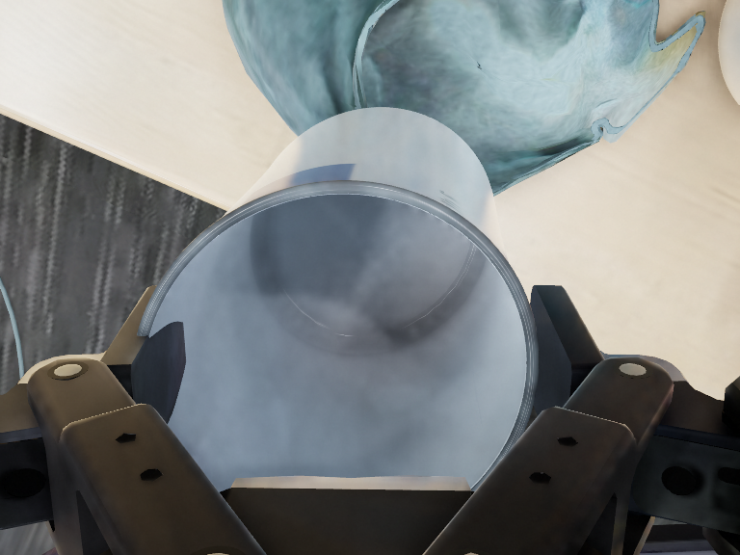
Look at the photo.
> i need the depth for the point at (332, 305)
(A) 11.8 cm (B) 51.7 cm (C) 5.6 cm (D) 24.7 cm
D
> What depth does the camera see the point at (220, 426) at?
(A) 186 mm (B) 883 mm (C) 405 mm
A
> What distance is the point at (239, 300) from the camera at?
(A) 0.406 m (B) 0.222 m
B
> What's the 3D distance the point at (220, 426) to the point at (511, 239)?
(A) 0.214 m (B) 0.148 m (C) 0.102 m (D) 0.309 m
A
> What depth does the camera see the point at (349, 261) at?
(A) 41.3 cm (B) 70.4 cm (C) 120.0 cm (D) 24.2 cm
D
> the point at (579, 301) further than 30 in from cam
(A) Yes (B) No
B
